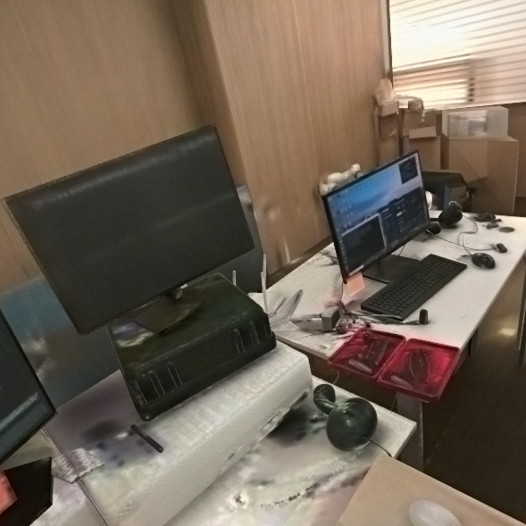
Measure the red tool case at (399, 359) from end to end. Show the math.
Real span ≈ 31.3 cm
Opposite edges: (345, 342), (449, 376)
Span in the image = √((449 − 345)² + (376 − 342)²) = 109 px
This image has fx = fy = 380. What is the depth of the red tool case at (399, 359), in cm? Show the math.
Depth = focal length × real span / span in the image = 380 × 31.3 / 109 = 109.1 cm
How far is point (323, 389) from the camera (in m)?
0.976
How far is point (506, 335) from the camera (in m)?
2.101
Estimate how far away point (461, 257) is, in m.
1.517
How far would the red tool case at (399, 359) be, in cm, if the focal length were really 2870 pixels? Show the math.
Depth = focal length × real span / span in the image = 2870 × 31.3 / 109 = 824.1 cm
